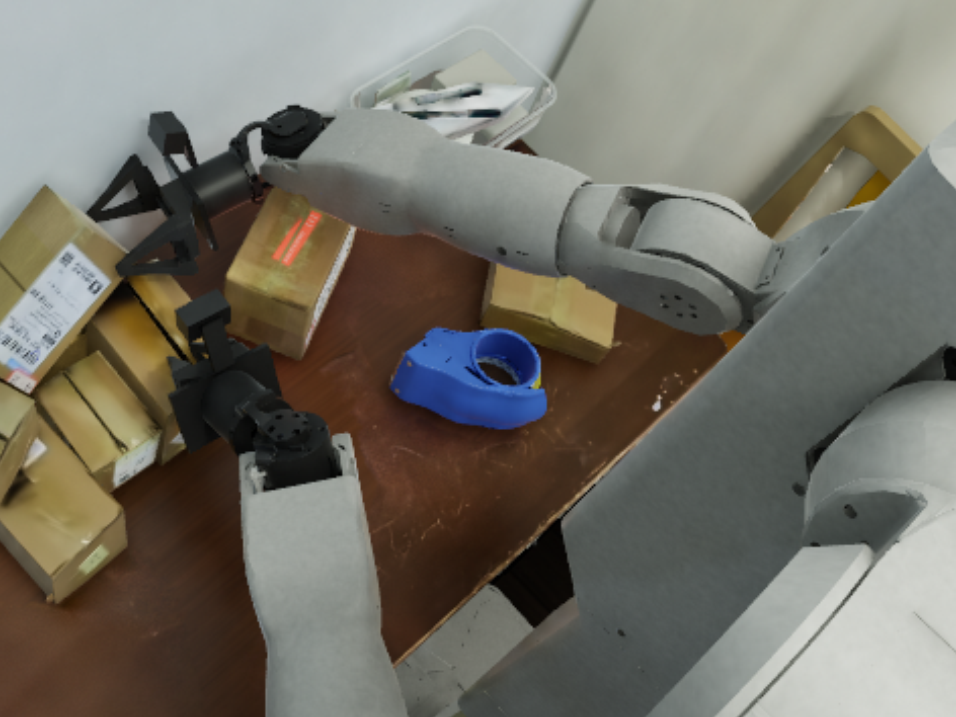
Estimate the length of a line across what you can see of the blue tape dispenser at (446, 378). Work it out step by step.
Real size ≈ 16.4 cm
Edge pixels: (391, 378), (540, 378)
Size in the image = 540 - 391 = 149 px
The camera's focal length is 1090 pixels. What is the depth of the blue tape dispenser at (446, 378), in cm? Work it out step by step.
Distance = focal length * real size / size in the image = 1090 * 16.4 / 149 = 120.0 cm
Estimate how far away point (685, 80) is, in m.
1.611
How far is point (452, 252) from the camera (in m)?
1.320
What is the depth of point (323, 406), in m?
1.198
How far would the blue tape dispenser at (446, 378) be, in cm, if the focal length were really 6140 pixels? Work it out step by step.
Distance = focal length * real size / size in the image = 6140 * 16.4 / 149 = 675.8 cm
